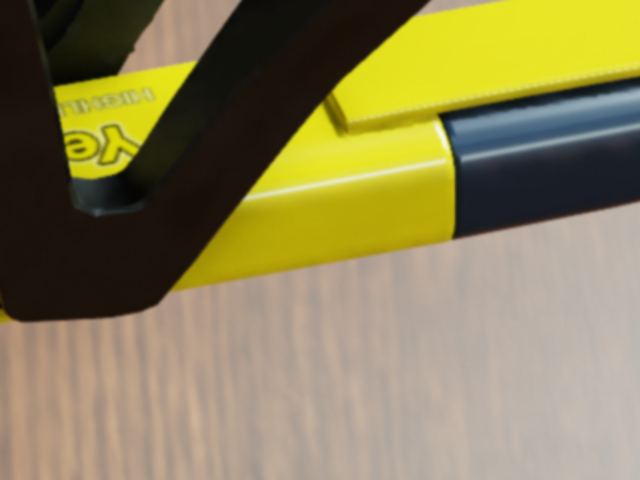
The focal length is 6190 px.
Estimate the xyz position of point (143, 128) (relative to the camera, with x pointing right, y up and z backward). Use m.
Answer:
(-0.017, 0.011, -0.585)

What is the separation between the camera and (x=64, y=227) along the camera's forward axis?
1.858ft

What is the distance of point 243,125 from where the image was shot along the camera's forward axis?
56.3 centimetres

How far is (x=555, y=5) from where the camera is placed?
0.598m

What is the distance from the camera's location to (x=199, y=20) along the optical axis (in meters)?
0.725

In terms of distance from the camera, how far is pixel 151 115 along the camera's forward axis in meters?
0.587

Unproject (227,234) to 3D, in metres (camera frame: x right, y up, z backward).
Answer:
(-0.009, 0.000, -0.581)

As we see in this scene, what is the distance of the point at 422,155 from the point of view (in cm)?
58.4

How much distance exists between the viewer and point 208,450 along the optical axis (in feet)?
2.231

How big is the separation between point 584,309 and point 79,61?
120 millimetres

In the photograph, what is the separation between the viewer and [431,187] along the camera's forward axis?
58.5 centimetres

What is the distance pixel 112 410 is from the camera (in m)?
0.683

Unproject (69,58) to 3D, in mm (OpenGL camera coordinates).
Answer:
(-24, 17, -594)
